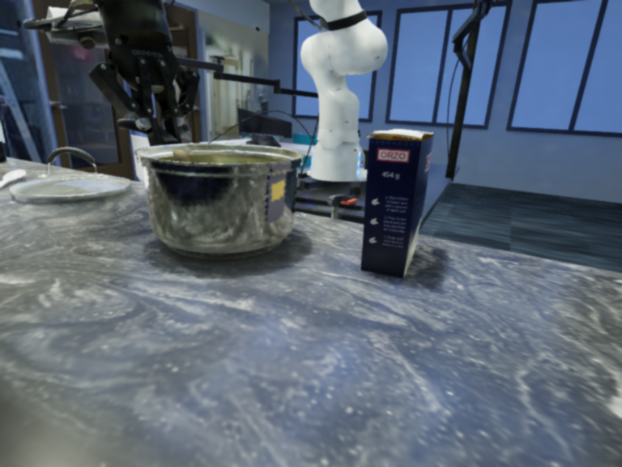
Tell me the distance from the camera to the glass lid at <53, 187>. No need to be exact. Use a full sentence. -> The glass lid at <53, 187> has a depth from the camera of 54 cm.
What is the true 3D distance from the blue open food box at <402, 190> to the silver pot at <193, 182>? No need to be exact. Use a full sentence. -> The vector from the blue open food box at <402, 190> to the silver pot at <193, 182> has a length of 19 cm.
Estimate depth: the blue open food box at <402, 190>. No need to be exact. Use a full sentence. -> Relative to the camera, the blue open food box at <402, 190> sits at a depth of 32 cm.
